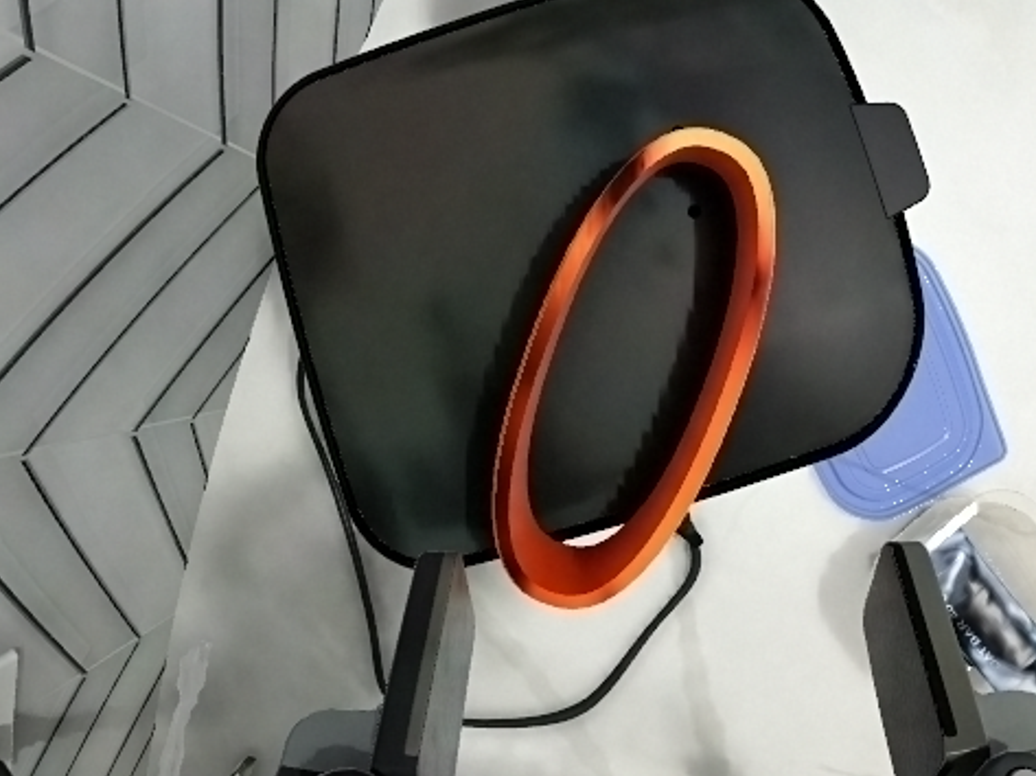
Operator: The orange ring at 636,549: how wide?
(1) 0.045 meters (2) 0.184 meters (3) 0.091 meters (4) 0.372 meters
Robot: 1
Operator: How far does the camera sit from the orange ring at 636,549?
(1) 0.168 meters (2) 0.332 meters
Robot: 1
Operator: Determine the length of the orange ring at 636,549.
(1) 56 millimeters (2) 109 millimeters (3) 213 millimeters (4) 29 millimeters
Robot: 2
